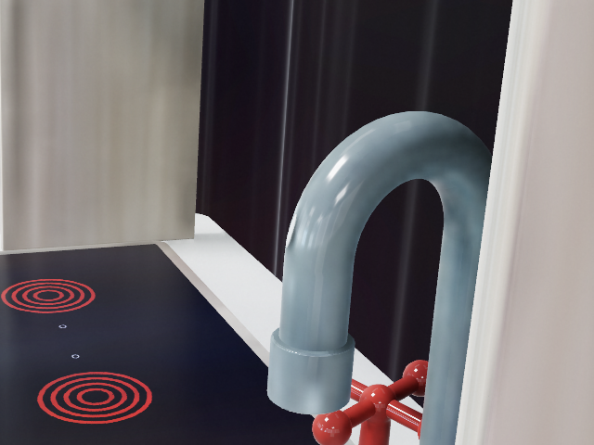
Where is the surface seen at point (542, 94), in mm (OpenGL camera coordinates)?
(36, 19, -157)

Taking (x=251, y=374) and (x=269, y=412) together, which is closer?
(x=269, y=412)

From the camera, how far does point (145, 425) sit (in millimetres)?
444

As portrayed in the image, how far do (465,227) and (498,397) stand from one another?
0.124m

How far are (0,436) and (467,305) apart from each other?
0.220 meters

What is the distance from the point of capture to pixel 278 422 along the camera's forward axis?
45.5 centimetres

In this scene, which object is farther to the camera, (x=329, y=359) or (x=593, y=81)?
(x=329, y=359)

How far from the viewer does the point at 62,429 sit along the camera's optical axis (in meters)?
0.436

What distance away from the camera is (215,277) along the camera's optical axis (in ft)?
2.050

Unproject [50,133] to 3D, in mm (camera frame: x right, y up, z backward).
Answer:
(-146, 53, -631)

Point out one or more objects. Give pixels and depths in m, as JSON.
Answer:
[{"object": "faucet", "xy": [363, 163], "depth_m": 0.261}]

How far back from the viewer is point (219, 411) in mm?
461

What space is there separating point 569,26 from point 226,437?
0.315m

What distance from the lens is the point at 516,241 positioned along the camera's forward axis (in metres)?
0.164

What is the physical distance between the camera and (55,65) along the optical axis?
619 mm

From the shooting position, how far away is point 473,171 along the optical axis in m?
0.281

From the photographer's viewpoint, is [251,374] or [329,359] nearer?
[329,359]
